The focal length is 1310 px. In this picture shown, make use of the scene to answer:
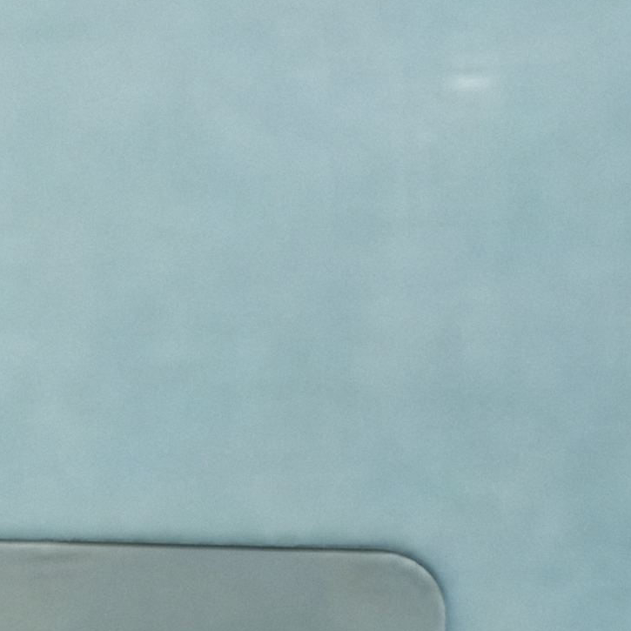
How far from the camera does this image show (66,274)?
1.045ft

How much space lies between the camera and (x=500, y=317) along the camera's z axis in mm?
319

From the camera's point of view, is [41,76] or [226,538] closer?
[41,76]

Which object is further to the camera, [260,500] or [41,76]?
[260,500]

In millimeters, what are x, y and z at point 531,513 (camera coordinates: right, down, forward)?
(54, 49, 329)

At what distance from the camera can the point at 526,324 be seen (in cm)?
31.9

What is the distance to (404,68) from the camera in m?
0.307

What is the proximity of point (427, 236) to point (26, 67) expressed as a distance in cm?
10.4

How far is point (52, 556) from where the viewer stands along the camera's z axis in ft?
1.085

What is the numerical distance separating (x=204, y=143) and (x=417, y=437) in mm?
89

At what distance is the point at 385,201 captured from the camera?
12.34 inches

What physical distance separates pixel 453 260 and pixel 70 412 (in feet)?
0.332

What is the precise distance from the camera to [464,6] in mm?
303

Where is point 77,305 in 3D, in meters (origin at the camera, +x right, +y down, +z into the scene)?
(-0.058, -0.003, 0.320)

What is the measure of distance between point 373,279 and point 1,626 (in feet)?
0.422

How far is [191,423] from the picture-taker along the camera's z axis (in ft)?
1.069

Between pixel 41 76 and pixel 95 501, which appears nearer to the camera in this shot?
pixel 41 76

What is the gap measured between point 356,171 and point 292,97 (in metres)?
0.023

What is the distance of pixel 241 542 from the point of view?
332mm

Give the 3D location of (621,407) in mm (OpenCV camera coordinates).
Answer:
(75, 23, 323)

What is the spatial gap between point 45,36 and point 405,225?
0.097 meters
